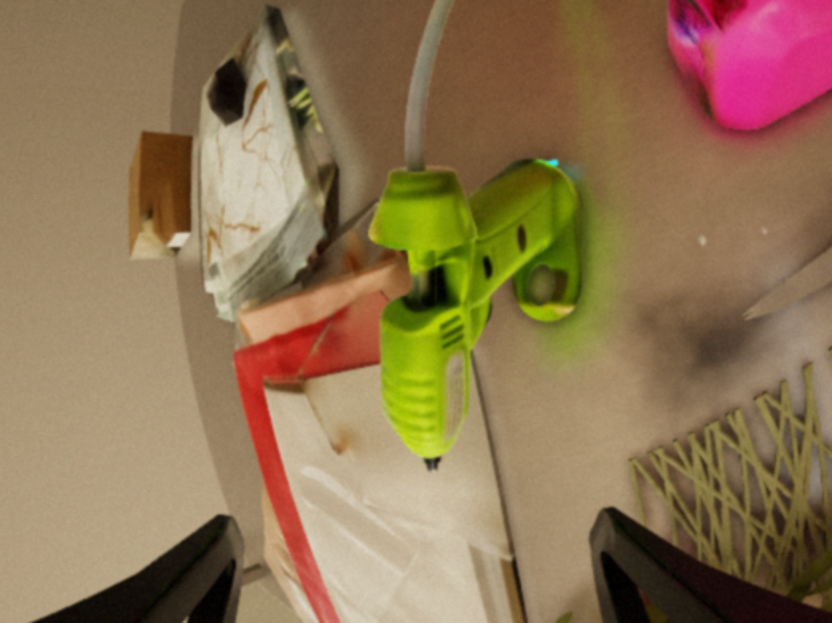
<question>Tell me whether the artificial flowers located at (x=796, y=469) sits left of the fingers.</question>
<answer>no</answer>
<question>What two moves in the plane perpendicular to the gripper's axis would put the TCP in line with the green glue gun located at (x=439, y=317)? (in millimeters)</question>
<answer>To line the gripper up with the green glue gun located at (x=439, y=317) in its own frame, it should move 9 millimeters to the right and 32 millimeters up.</answer>
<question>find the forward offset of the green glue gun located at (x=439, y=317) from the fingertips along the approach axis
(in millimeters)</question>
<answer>I'd say 82 millimeters.</answer>
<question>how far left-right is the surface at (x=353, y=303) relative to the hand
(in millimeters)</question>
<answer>Around 53 millimeters to the left.</answer>
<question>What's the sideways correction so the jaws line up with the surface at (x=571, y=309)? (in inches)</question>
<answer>For the surface at (x=571, y=309): 3.8 inches to the right.</answer>
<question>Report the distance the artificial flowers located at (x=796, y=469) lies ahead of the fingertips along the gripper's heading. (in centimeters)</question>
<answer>About 2.7 centimeters, forward only.</answer>
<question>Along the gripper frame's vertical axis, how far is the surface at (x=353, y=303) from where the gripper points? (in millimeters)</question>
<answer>For the arm to point straight at the surface at (x=353, y=303), its up/down shift in the gripper's frame is 33 millimeters down.</answer>
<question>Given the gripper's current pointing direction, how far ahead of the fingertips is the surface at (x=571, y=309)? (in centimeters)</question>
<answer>15.0 centimeters or so.</answer>
